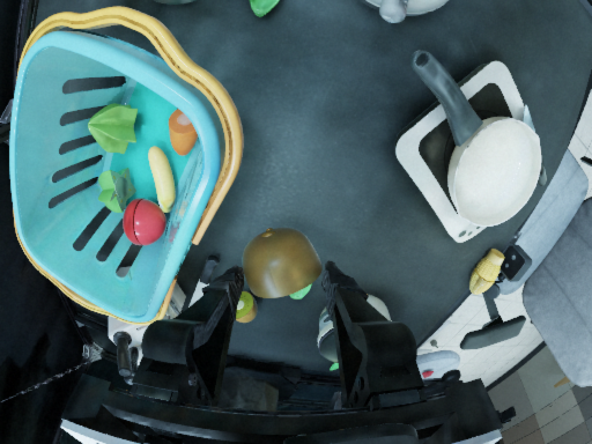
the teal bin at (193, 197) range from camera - 151 millimetres
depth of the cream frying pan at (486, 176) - 239 millimetres
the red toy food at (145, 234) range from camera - 265 millimetres
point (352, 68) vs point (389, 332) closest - point (389, 332)
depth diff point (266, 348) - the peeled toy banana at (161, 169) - 216 millimetres
